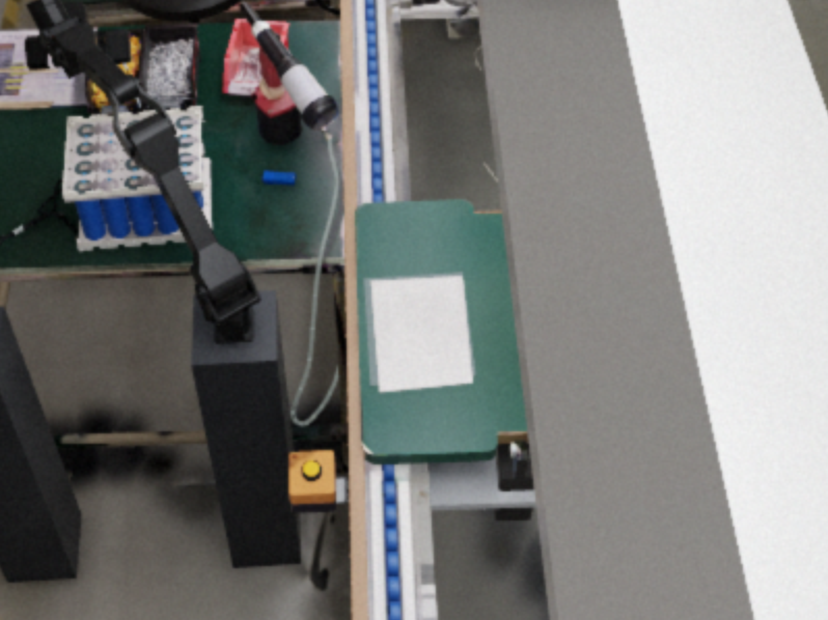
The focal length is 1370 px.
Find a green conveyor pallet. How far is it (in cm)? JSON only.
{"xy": [411, 428], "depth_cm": 210.4}
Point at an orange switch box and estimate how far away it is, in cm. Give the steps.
Pixel: (322, 484)
Edge pixels: (316, 452), (320, 511)
Size in pixels = sqrt((320 - 316)^2 + (511 - 452)^2) = 59 px
Real size ≈ 8.9 cm
Distance = focal length * real size / size in pixels = 1370 * 8.9 / 59 = 206.7 cm
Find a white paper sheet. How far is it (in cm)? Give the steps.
Pixel: (399, 312)
Edge pixels: (367, 335), (468, 328)
Size in pixels = sqrt((468 - 367)^2 + (335 - 328)^2) = 101 px
Real size ≈ 16.4 cm
Distance = focal length * real size / size in pixels = 1370 * 16.4 / 101 = 222.5 cm
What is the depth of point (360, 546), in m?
1.986
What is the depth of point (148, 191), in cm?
229.2
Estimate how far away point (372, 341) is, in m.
2.210
